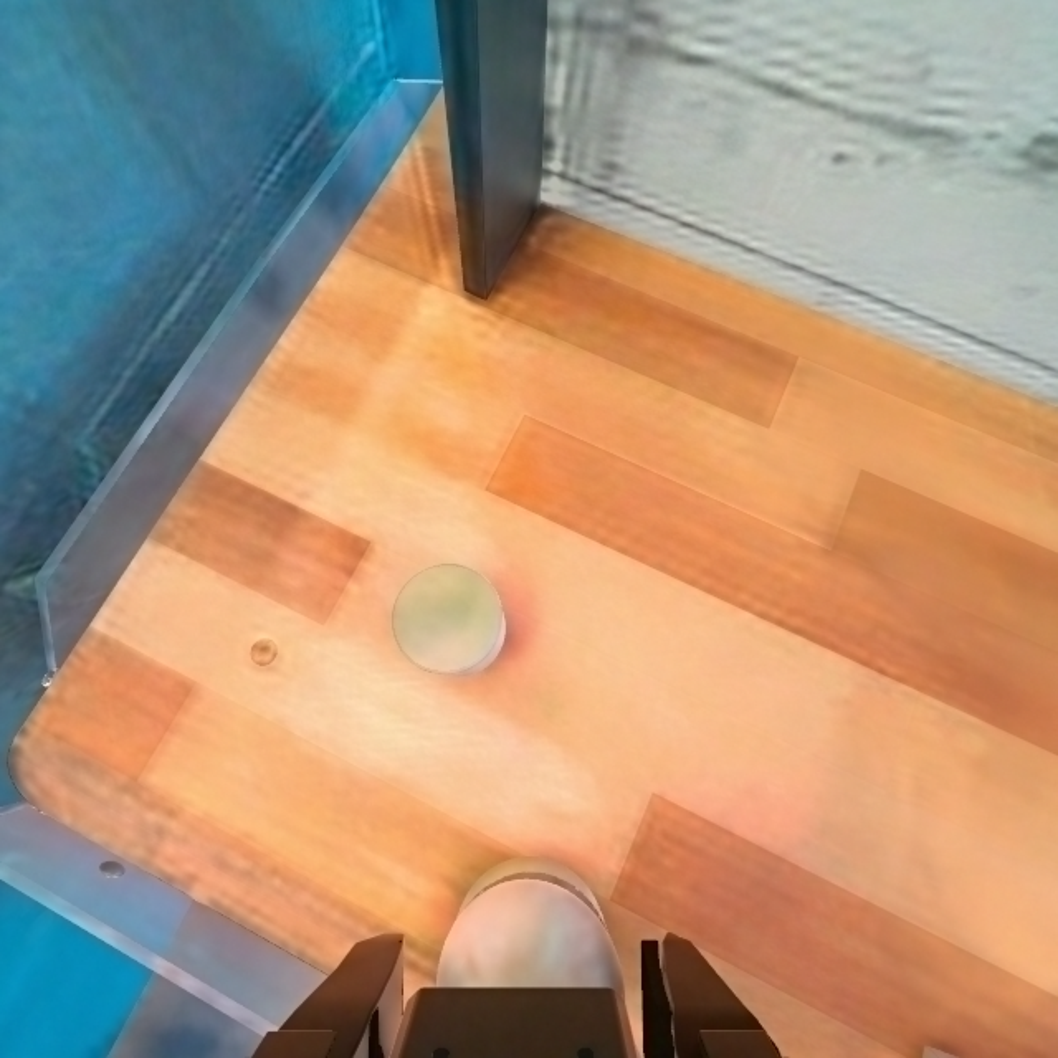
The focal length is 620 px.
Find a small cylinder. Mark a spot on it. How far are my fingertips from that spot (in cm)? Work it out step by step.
Where the fingertips would meet: at (520, 977), depth ≈ 14.0 cm
Small cylinder: at (453, 614), depth ≈ 15.9 cm
Forward = object depth - fingertip depth = 15.9 - 14.0 = 1.9 cm
Right of the fingertips ≈ -1.7 cm
Down from the fingertips ≈ -7.9 cm
Total distance = sqrt(forward^2 + right^2 + down^2) = sqrt(1.9^2 + (-1.7)^2 + (-7.9)^2) = 8.3 cm
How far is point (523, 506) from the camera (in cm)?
19.8
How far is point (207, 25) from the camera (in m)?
0.22
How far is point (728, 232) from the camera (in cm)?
20.3
